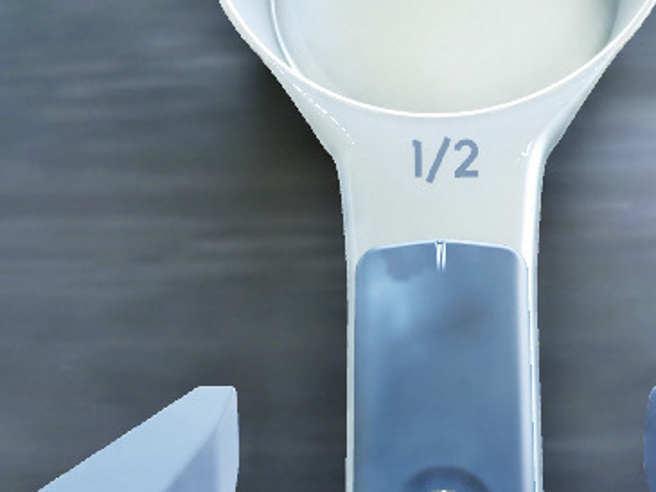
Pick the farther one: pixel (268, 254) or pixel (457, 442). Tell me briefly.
Farther: pixel (268, 254)

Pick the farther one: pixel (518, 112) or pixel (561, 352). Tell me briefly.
Farther: pixel (561, 352)

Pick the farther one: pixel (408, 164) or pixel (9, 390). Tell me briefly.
Farther: pixel (9, 390)

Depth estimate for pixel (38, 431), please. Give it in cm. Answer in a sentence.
I'd say 16.7 cm.

